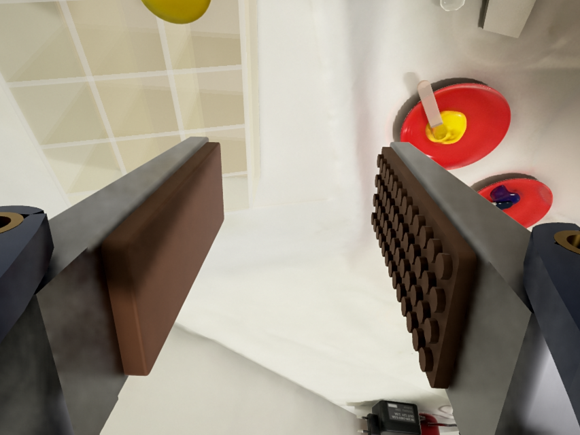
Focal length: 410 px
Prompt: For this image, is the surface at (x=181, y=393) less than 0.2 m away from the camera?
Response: No.

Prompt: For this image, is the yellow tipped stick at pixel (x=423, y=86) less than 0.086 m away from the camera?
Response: No.

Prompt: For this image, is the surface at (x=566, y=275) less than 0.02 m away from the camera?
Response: No.

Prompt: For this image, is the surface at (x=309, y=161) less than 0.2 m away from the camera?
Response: No.

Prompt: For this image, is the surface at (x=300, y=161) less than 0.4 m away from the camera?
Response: Yes.

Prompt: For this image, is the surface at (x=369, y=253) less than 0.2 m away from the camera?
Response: No.

